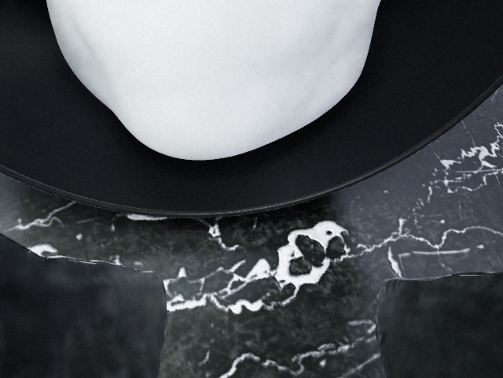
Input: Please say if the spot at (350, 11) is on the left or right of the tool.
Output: right
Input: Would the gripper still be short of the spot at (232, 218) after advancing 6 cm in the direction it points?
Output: yep
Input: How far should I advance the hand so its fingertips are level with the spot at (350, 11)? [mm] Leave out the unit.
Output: 114
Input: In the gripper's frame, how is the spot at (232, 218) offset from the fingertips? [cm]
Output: left by 1.4, down by 7.3 and forward by 12.2
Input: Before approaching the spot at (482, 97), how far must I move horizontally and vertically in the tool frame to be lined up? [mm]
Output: right by 82 and down by 10
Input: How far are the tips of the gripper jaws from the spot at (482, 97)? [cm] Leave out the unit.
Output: 14.0
